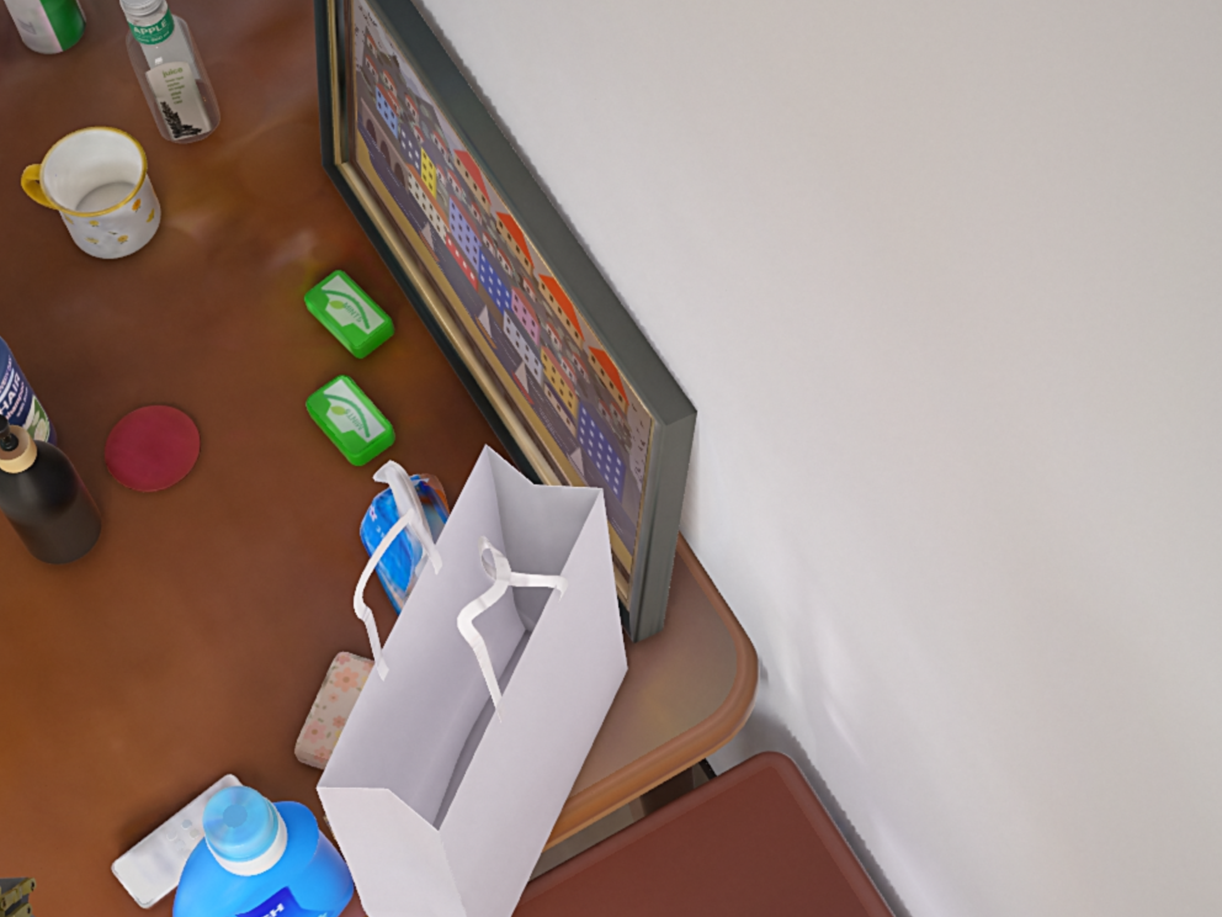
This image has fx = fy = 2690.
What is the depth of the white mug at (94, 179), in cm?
253.1
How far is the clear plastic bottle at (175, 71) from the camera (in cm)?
269.0
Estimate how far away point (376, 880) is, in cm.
223.5
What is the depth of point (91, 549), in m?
2.518
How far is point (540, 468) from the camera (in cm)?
248.6
